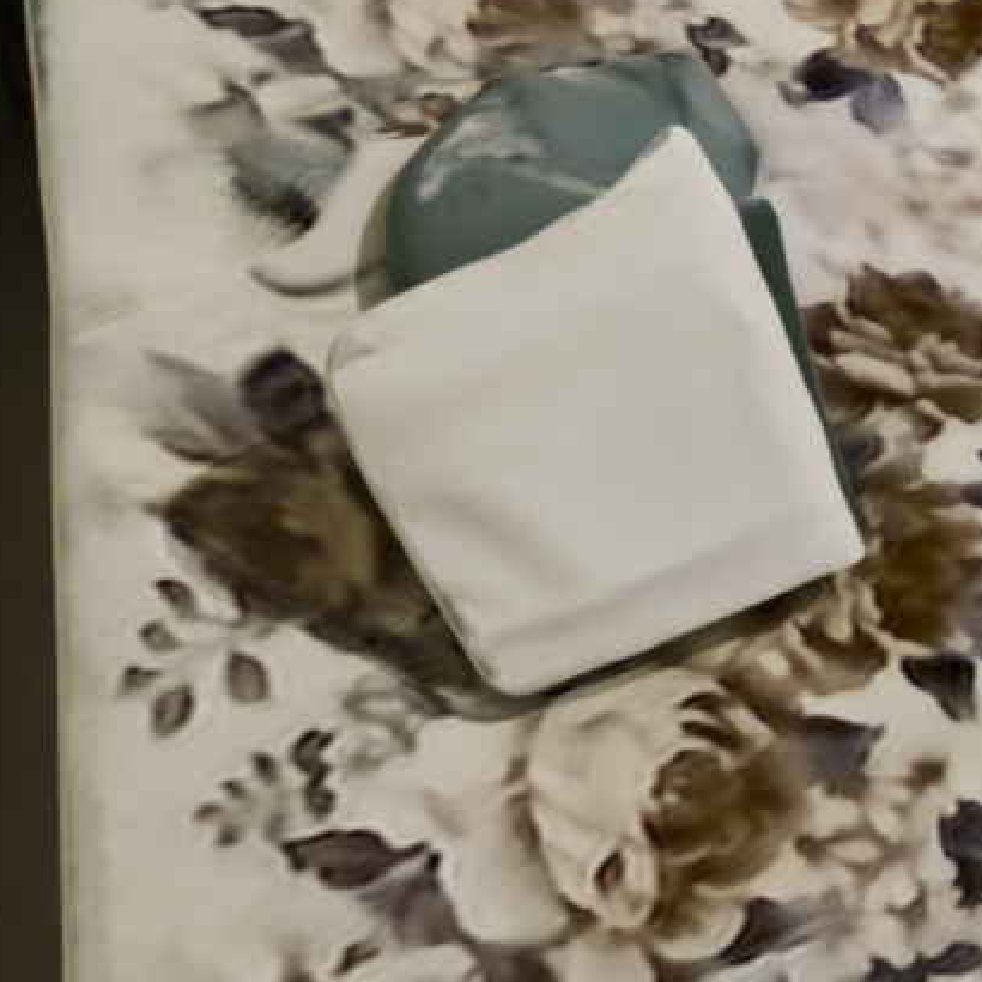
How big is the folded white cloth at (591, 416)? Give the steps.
Actual size ~ 25.2 cm
Edges: (378, 505), (787, 335)
Apparent size = sqrt((787 - 378)**2 + (505 - 335)**2) = 443 px
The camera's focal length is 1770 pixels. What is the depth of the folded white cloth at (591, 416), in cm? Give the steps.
Distance from the camera = focal length * actual size / apparent size = 1770 * 25.2 / 443 = 100.7 cm
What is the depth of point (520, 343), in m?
0.976
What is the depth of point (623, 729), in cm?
98.1
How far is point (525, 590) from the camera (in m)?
0.967
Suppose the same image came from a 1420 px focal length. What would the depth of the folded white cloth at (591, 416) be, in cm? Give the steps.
Distance from the camera = focal length * actual size / apparent size = 1420 * 25.2 / 443 = 80.8 cm
